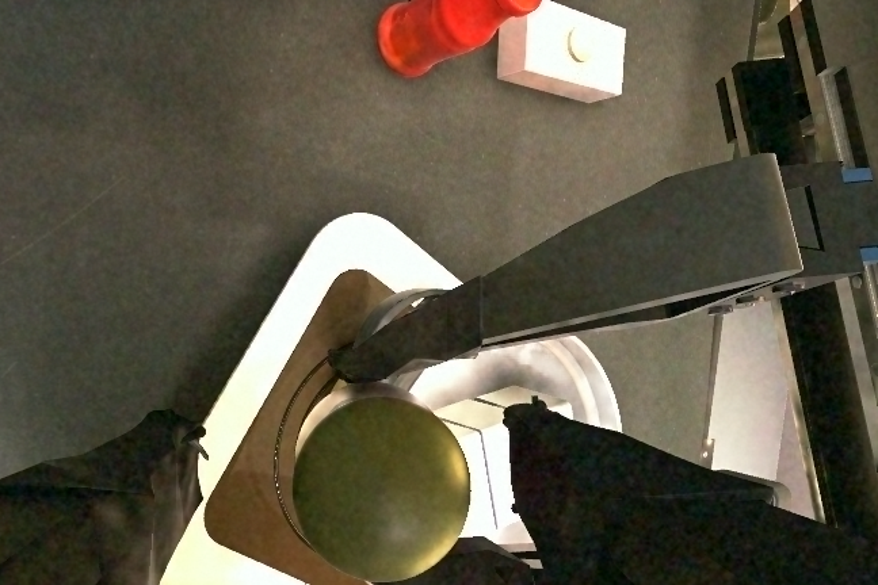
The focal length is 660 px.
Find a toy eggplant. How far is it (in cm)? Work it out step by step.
Pixel: (377, 467)
Opposite edges: (292, 482), (471, 482)
Size in the image = 471 - 292 = 179 px
True size ≈ 2.3 cm
Distance = focal length × true size / size in the image = 660 × 2.3 / 179 = 8.5 cm
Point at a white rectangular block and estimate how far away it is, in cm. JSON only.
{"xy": [569, 37], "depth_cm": 32.7}
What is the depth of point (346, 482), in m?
0.081
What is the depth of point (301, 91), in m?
0.279
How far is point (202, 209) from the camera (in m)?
0.259
